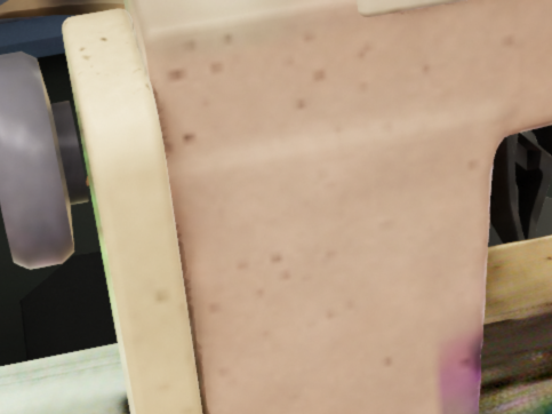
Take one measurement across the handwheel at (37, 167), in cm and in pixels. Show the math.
True size ~ 9.0 cm
Opposite edges: (15, 52), (57, 264)
Size in the image = sqrt((57 - 15)**2 + (264 - 52)**2) = 216 px
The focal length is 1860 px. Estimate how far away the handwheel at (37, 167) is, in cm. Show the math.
Depth = focal length * true size / size in the image = 1860 * 9.0 / 216 = 77.5 cm
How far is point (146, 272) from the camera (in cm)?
78.5
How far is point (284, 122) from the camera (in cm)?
78.0
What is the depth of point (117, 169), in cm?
75.0
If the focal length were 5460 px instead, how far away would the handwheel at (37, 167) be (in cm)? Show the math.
Depth = focal length * true size / size in the image = 5460 * 9.0 / 216 = 227.5 cm
